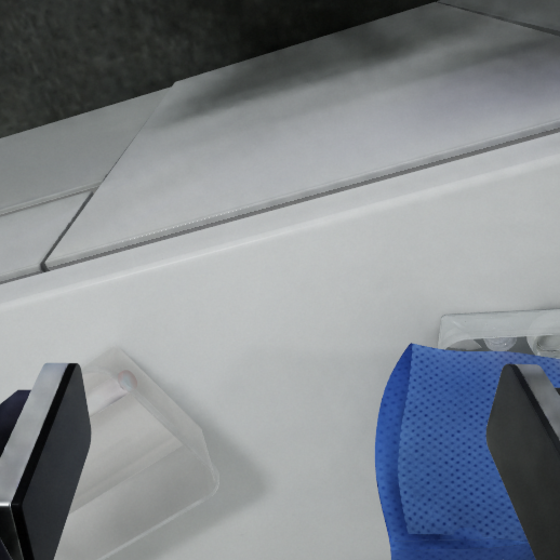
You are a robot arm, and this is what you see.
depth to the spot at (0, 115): 1.220 metres
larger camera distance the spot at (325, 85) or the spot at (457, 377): the spot at (325, 85)
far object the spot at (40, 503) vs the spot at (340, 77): the spot at (340, 77)
